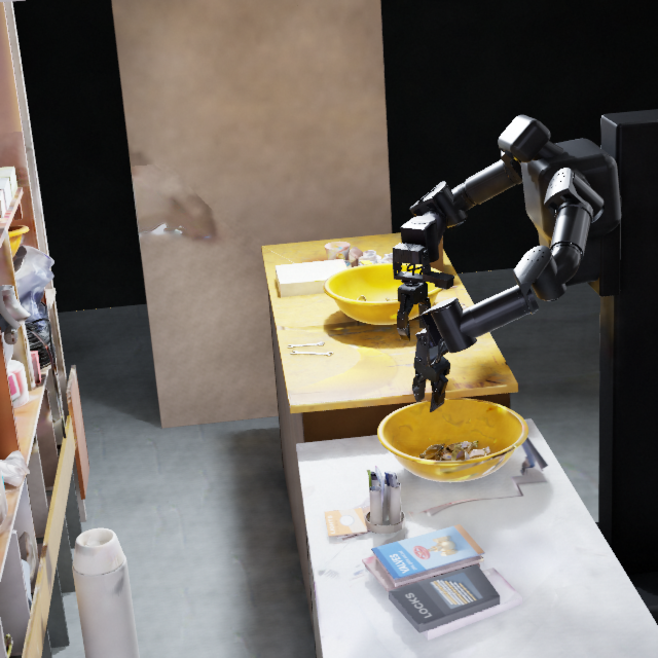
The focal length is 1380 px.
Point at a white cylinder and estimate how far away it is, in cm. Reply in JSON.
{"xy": [101, 640], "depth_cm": 381.4}
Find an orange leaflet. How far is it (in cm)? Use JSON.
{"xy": [342, 520], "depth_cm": 336.5}
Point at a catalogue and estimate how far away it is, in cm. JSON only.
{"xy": [445, 541], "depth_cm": 316.5}
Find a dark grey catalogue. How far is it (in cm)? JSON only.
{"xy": [464, 595], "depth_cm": 296.2}
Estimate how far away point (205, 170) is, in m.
5.510
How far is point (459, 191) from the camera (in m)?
4.090
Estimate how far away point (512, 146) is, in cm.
367.8
